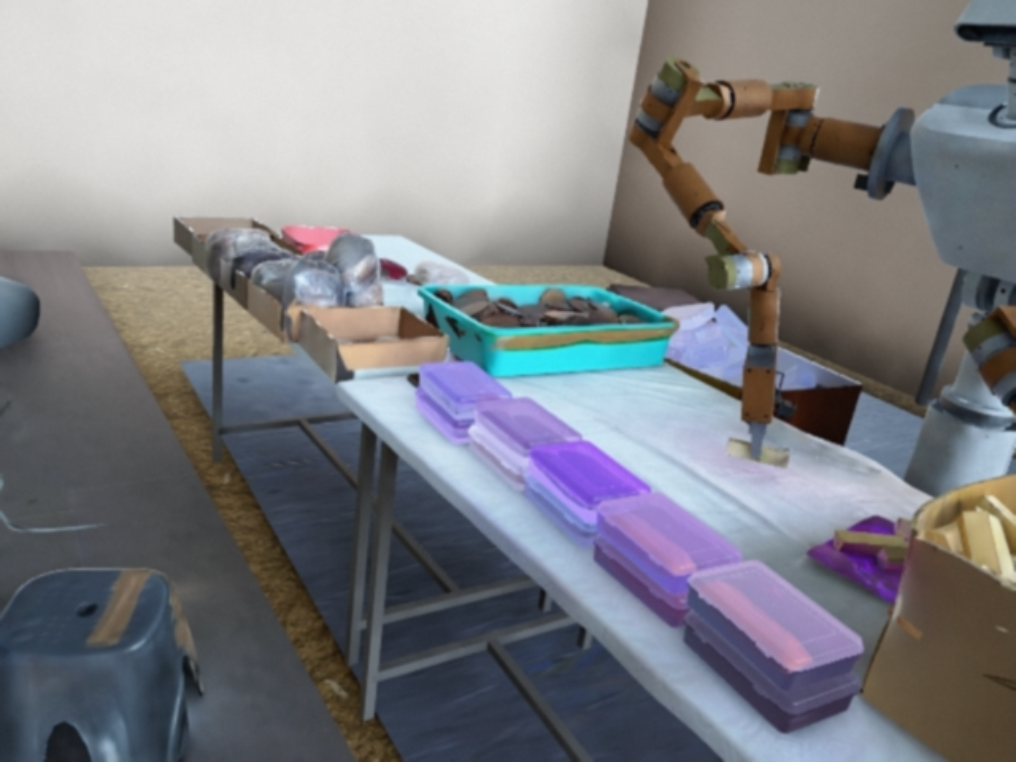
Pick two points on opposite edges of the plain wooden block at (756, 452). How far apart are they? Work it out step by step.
Actual size ~ 9.5 cm
Edges: (727, 445), (788, 460)
Size in pixels = sqrt((788 - 727)**2 + (460 - 445)**2) = 63 px
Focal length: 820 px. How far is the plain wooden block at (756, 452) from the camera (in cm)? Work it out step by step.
Distance from the camera = focal length * actual size / size in pixels = 820 * 9.5 / 63 = 123.7 cm
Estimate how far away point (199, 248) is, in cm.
204.2
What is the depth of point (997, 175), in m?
1.293
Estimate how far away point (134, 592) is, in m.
1.456
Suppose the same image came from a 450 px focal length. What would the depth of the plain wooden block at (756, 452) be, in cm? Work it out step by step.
Distance from the camera = focal length * actual size / size in pixels = 450 * 9.5 / 63 = 67.9 cm
